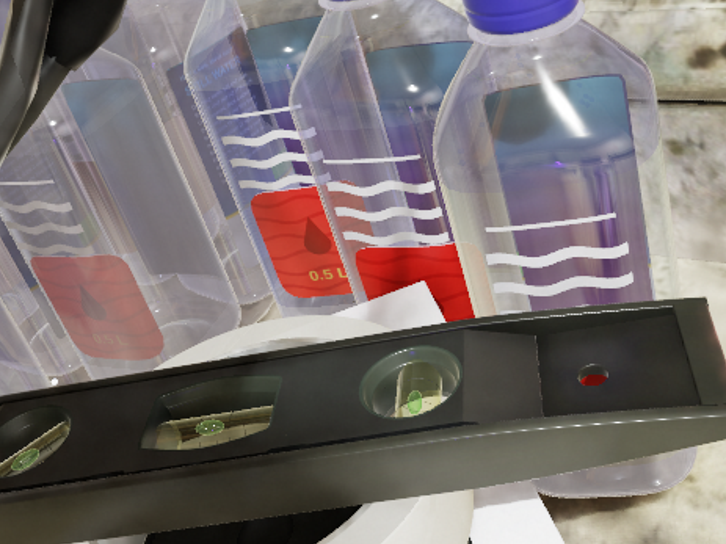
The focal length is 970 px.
Which is nearest the camera out of the spot at 356,188 and the spot at 474,326? Answer in JSON. Answer: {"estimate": "spot at 474,326"}
From where the camera sits, does the black bar at 497,430 lie nearer than the spot at 681,155? Answer in JSON. Answer: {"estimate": true}
Of the spot at 676,65 and the spot at 79,466, which lies nearer to the camera? Answer in JSON. Answer: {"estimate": "spot at 79,466"}
Range to the spot at 447,272? (Unit: inches) Answer in JSON. Answer: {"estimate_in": 12.9}
the camera and the spot at 344,389 more than 10in apart? Answer in JSON. Answer: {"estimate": false}
What's the length of the vector from the black bar at 497,430 to the spot at 447,272? (Unit: inches) Answer in JSON. Answer: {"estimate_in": 5.3}
How long would a straight line from the spot at 681,155 to the spot at 474,326 be? (Unit: inches) Answer in JSON. Answer: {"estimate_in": 7.4}
